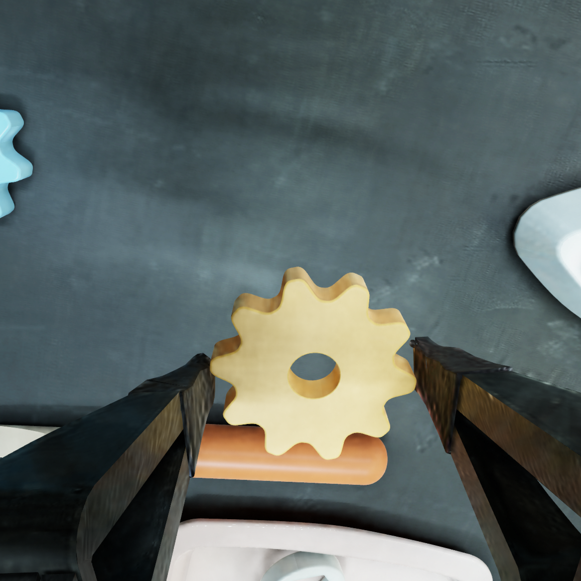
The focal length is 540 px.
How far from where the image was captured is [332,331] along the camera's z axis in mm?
137

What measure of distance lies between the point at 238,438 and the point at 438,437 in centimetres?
8.4

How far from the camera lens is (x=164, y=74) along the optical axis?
0.174 metres

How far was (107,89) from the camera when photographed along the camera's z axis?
17.5 centimetres

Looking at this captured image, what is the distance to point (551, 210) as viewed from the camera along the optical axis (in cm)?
18.0

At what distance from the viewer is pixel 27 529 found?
73mm

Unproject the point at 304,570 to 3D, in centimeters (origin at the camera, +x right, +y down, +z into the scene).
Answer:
(0.6, 11.7, 22.5)

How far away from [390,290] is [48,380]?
136mm

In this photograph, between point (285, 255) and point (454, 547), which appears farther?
point (454, 547)

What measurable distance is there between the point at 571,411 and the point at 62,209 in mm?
166

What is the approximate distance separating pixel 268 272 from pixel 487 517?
0.367 ft

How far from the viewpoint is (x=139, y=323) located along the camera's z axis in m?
0.204

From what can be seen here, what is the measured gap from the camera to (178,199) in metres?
0.188

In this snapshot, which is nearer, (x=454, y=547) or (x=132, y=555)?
(x=132, y=555)

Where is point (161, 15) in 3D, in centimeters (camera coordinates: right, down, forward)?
(-3.9, -8.4, 16.8)

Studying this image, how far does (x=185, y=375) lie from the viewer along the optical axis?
0.435 feet

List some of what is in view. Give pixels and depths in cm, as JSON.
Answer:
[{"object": "yellow toy", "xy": [354, 392], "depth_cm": 14.3}]
